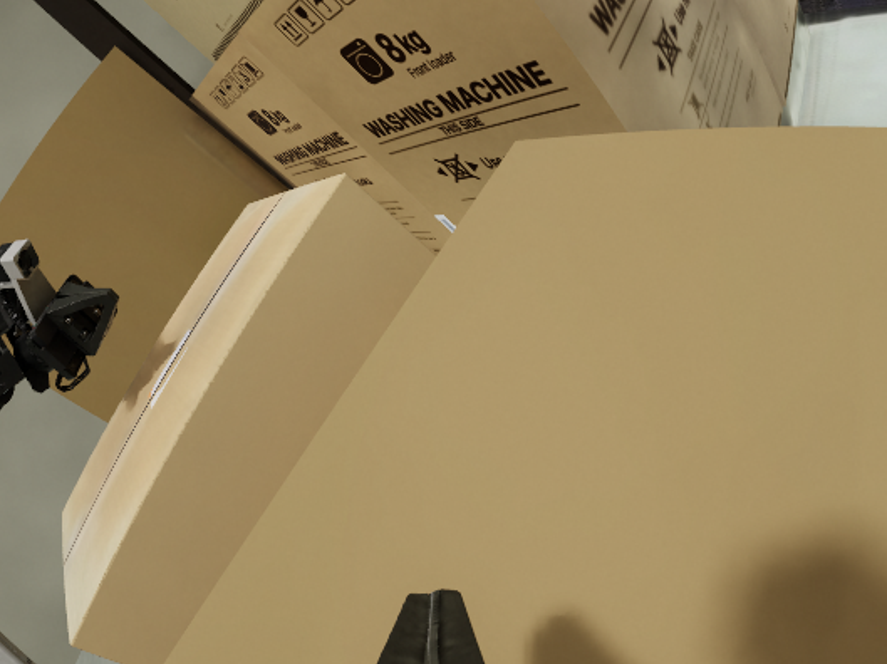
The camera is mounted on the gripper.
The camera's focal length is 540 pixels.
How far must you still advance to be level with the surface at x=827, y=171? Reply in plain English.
Still 8.5 cm.
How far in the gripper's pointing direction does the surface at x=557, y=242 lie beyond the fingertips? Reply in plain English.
15.0 cm in the pointing direction.
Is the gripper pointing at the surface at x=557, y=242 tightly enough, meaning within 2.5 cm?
no
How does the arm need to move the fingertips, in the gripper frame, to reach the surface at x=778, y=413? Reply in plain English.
Estimate: 8.7 cm to the right, 1.5 cm up and 3.8 cm forward.
